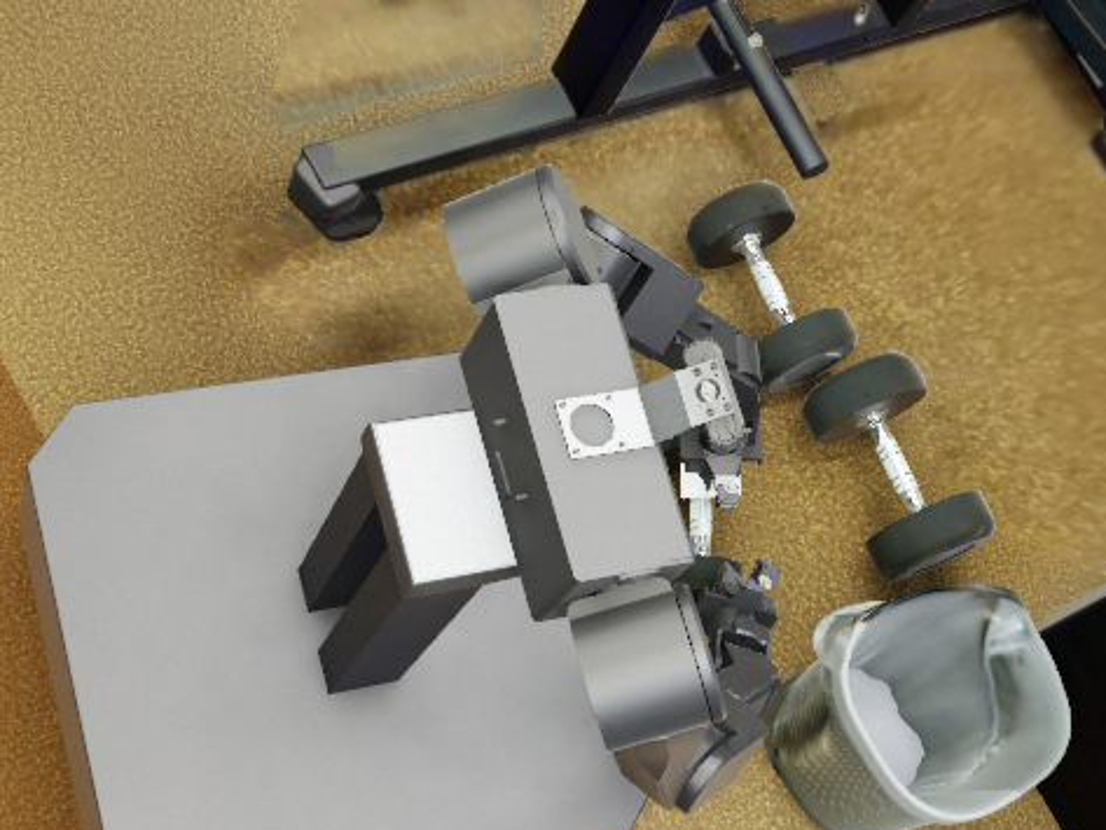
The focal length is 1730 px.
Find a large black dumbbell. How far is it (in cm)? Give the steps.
Pixel: (859, 398)
Edges: (847, 367), (945, 563)
Size in pixels = sqrt((945 - 847)^2 + (563 - 367)^2) = 219 px
Real size: about 29.5 cm
Depth = focal length * real size / size in pixels = 1730 * 29.5 / 219 = 233.0 cm
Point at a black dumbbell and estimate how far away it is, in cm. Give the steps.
Pixel: (754, 220)
Edges: (724, 194), (816, 376)
Size in pixels = sqrt((816 - 724)^2 + (376 - 194)^2) = 204 px
Real size: about 28.2 cm
Depth = focal length * real size / size in pixels = 1730 * 28.2 / 204 = 239.1 cm
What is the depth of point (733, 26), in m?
2.453
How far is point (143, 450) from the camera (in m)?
1.897
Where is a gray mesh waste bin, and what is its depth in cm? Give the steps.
Pixel: (978, 676)
Edges: (885, 603), (938, 822)
Size in pixels = sqrt((938 - 885)^2 + (822 - 603)^2) = 225 px
Real size: about 26.5 cm
Depth = focal length * real size / size in pixels = 1730 * 26.5 / 225 = 203.8 cm
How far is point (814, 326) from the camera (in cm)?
230.9
